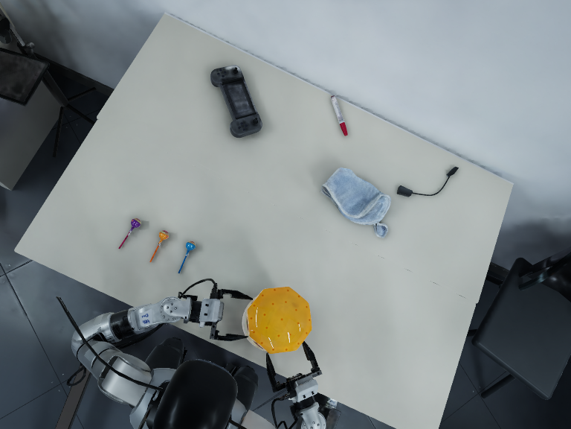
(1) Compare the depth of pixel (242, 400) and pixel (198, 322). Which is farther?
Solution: pixel (242, 400)
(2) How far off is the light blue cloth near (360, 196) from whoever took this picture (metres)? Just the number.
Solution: 1.4
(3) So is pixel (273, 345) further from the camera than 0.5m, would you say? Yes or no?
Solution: yes
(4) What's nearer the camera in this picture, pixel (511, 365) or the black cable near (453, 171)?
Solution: black cable near (453, 171)
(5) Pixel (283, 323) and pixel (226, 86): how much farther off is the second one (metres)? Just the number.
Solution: 0.3
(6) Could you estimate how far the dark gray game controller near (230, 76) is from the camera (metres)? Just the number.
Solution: 1.4
